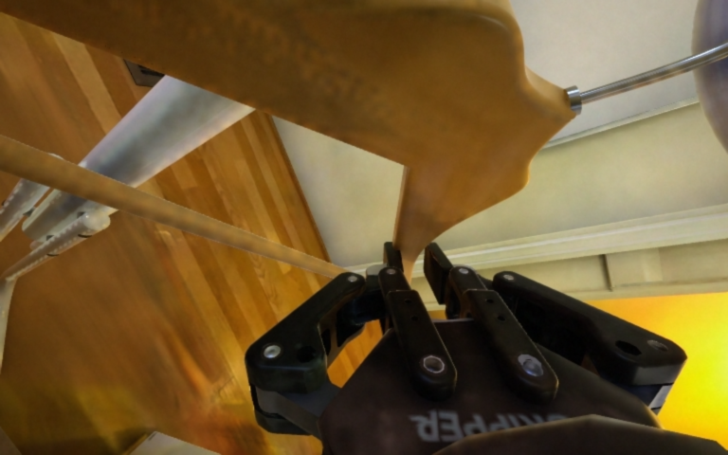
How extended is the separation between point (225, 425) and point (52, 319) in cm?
52.7

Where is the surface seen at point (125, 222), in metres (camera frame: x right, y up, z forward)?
(-0.631, 0.014, 0.695)

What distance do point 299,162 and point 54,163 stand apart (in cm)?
124.3

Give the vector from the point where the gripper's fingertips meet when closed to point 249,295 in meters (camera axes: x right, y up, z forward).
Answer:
(-0.445, -0.228, 0.787)

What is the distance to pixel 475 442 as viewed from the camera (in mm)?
38

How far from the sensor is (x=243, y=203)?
1.015 m

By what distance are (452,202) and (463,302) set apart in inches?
1.59

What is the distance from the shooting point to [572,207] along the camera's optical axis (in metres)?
0.890

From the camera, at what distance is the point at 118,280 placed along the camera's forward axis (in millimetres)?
657

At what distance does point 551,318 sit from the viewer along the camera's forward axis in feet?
0.334

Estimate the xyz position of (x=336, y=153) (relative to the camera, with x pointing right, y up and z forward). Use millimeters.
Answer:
(-121, 334, 1178)

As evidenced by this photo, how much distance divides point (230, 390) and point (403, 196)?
3.289ft

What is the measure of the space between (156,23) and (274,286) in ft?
3.607

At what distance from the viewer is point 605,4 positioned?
70.2 centimetres

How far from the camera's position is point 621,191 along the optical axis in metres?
0.825

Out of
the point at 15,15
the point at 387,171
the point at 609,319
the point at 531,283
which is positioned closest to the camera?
the point at 15,15

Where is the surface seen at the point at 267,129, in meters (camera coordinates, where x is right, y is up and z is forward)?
(-0.444, 0.453, 1.212)

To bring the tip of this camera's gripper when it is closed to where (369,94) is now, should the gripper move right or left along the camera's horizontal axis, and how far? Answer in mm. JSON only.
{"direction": "left", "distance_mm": 28}

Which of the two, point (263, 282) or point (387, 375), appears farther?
point (263, 282)

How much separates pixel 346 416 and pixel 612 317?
97mm

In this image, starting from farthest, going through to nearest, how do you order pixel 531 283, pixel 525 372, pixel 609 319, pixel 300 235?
pixel 300 235 → pixel 531 283 → pixel 609 319 → pixel 525 372

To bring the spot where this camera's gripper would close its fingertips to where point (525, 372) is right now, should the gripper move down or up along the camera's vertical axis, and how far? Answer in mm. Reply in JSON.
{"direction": "down", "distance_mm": 18}

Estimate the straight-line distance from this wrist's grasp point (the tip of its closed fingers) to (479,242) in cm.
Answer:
98.7

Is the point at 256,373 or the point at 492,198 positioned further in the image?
the point at 492,198

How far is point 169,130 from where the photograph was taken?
156 millimetres

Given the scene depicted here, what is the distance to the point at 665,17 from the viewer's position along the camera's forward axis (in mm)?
668

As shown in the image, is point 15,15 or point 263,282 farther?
point 263,282
